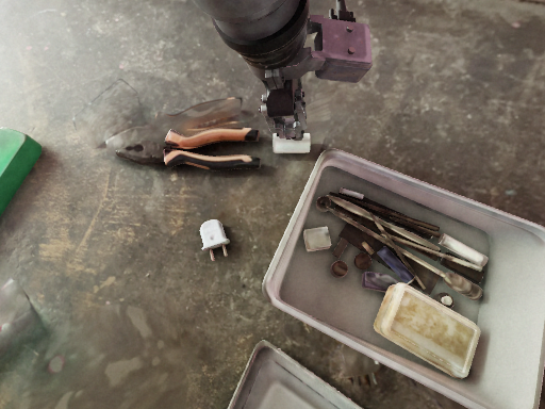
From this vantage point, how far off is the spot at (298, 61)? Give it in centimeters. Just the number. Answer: 24.9
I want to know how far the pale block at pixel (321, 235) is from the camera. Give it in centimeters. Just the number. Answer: 41.1
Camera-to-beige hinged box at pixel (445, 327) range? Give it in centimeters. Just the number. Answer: 35.8
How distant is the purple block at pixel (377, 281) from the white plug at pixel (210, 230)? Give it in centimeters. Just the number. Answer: 21.6
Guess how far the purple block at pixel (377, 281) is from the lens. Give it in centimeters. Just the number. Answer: 39.3
